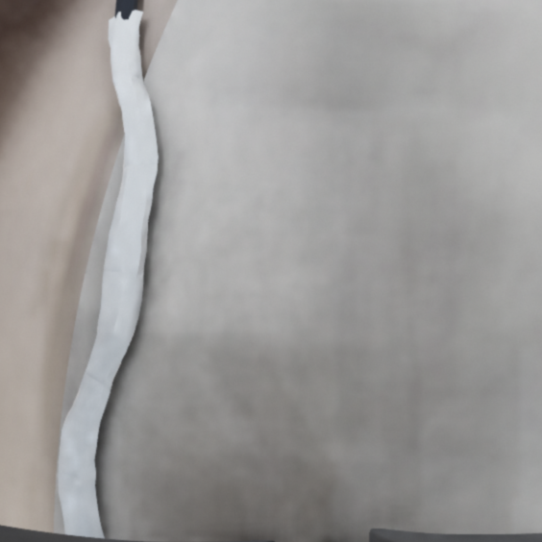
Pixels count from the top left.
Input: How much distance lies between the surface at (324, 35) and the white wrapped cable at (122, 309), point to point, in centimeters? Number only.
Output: 7.2
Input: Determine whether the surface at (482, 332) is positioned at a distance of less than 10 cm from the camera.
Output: Yes.
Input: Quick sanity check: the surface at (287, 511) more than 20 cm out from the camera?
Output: No.
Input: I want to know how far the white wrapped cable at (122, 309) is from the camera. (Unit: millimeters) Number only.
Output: 94
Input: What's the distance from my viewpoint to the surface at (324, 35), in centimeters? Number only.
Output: 10.0
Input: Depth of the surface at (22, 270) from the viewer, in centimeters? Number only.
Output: 11.0
